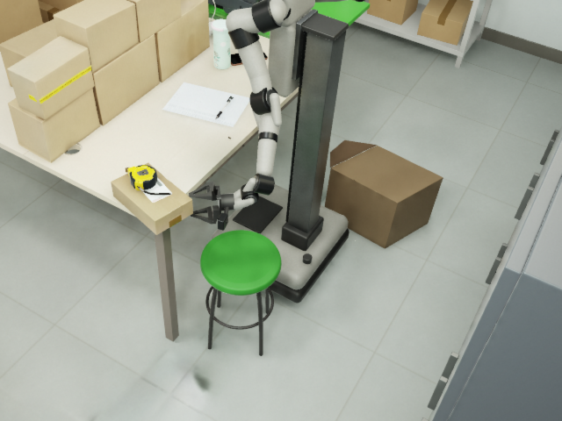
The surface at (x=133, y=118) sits 2.51 metres from the camera.
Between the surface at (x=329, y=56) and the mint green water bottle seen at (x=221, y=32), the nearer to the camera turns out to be the surface at (x=329, y=56).
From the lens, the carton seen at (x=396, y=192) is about 2.92 metres away.
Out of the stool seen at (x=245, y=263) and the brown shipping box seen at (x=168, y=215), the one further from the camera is the stool.
